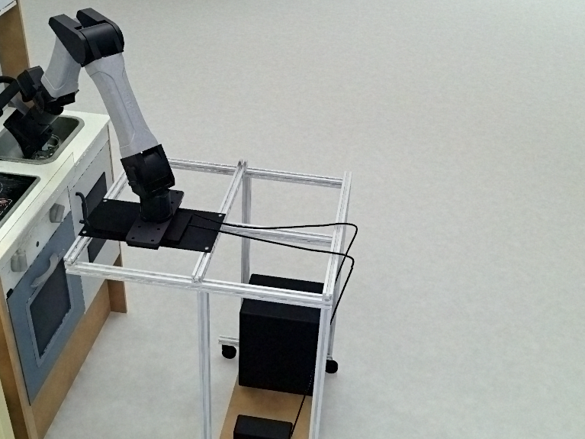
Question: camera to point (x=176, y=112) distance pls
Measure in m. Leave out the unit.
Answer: 3.46

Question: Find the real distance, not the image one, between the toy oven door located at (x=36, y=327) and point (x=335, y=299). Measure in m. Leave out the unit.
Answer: 0.76

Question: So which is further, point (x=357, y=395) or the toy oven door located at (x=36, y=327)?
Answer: point (x=357, y=395)

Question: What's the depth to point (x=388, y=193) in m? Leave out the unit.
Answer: 2.97

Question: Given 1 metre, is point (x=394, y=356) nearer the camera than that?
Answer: No.

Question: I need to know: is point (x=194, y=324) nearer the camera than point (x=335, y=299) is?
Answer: No.

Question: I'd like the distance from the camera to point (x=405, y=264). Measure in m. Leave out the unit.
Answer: 2.59

